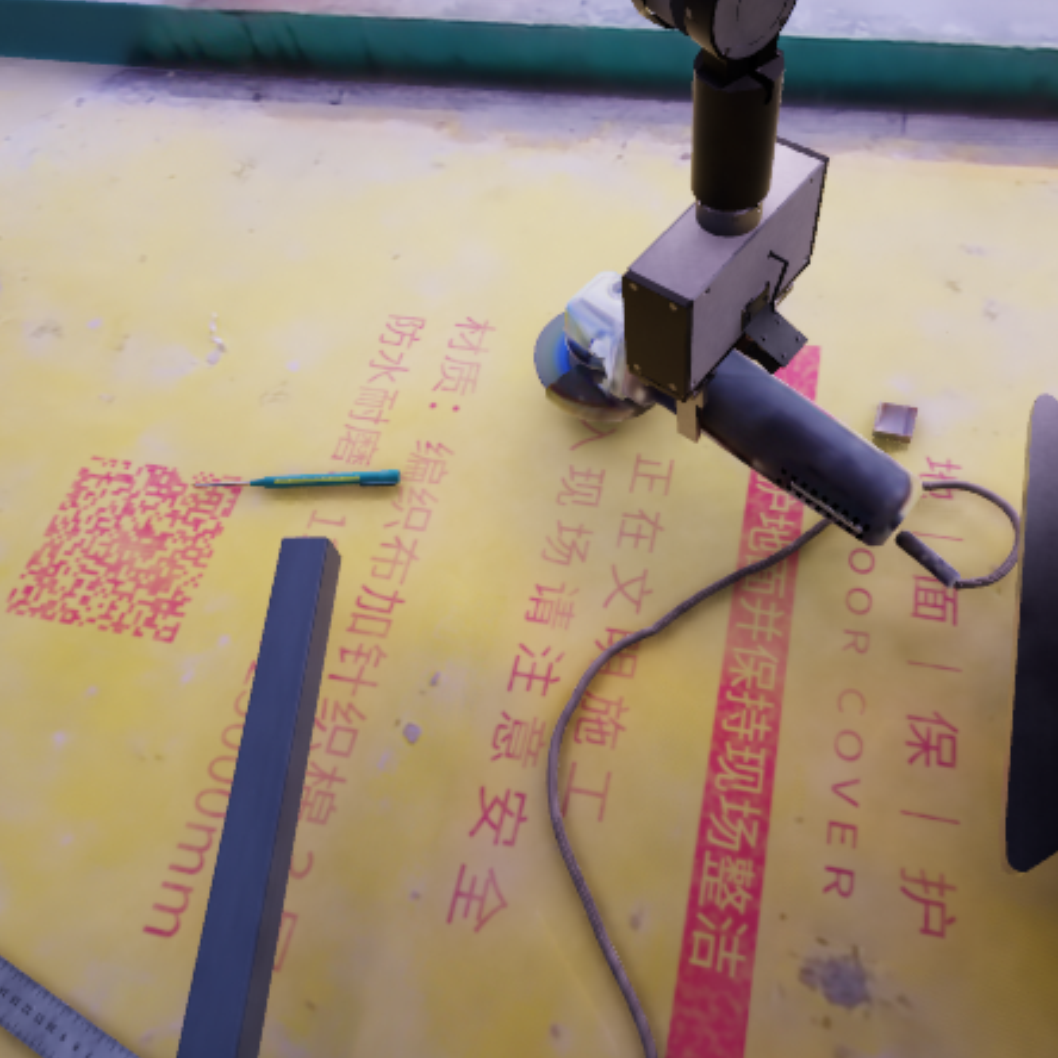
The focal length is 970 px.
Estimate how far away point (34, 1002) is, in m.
0.564
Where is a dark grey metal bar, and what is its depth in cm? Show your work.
Location: (241, 940)
Edge pixels: (228, 801), (297, 814)
Span in the image = sqrt((297 - 228)^2 + (814 - 801)^2) = 70 px
Actual span: about 3.7 cm
Distance = focal length * actual span / span in the image = 970 * 3.7 / 70 = 51.3 cm
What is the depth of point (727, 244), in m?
0.529
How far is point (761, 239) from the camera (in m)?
0.540
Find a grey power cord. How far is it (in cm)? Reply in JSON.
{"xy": [625, 987], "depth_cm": 53.7}
